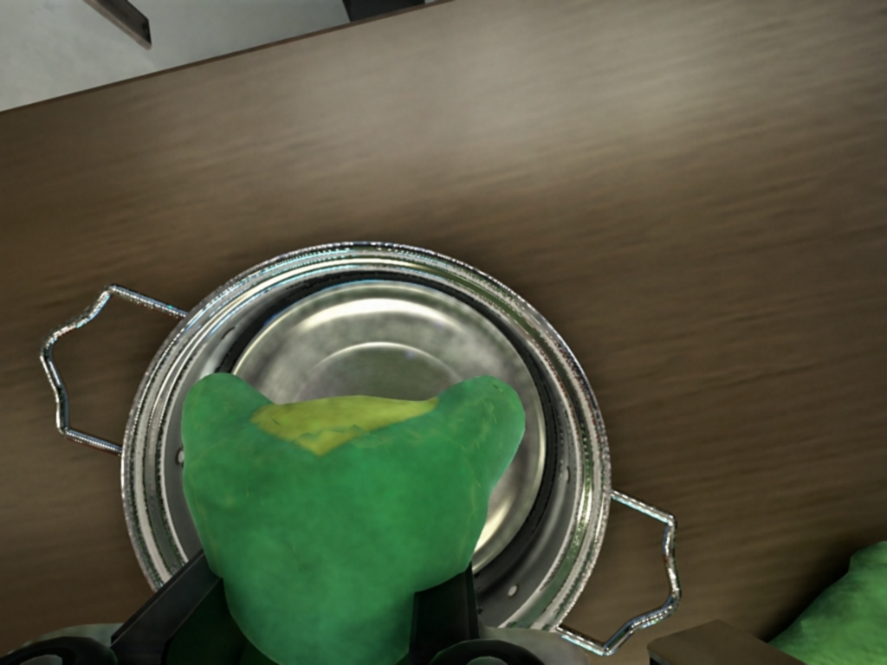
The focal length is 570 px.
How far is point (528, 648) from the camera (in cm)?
6.1
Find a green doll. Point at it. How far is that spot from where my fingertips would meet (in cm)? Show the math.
Where the fingertips would meet: at (350, 577), depth: about 9.3 cm
Green doll: at (320, 580), depth: about 6.6 cm
Forward = object depth - fingertip depth = 6.6 - 9.3 = -2.7 cm
Right of the fingertips: about 0.1 cm
Down from the fingertips: about -1.2 cm
Total distance = sqrt(forward^2 + right^2 + down^2) = sqrt((-2.7)^2 + 0.1^2 + (-1.2)^2) = 3.0 cm
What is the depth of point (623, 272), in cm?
14.1
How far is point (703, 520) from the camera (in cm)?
14.9
